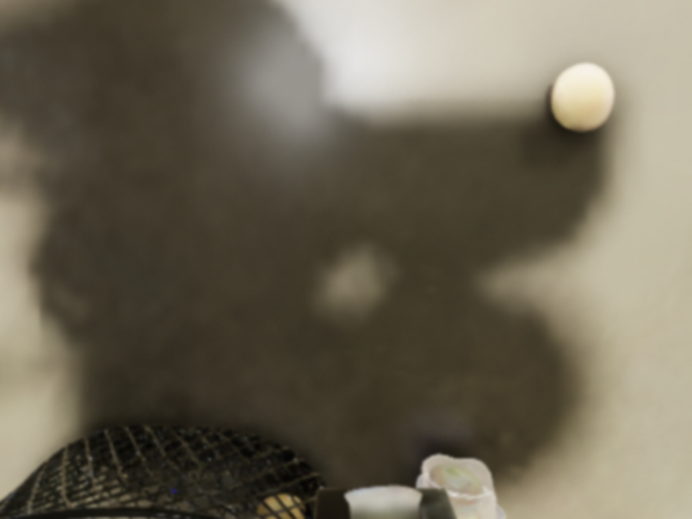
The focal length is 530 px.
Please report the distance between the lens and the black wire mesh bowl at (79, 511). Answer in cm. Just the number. 13.2
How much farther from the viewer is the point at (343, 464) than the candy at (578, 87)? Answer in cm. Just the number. 4.0
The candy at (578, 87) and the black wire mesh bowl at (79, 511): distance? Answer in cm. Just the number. 21.5
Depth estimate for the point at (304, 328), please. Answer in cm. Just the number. 23.2
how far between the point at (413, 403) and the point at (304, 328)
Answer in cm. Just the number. 6.2
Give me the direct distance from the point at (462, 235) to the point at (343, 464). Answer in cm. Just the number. 12.1
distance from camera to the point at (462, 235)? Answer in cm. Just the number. 22.5
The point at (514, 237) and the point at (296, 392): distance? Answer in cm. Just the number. 11.7
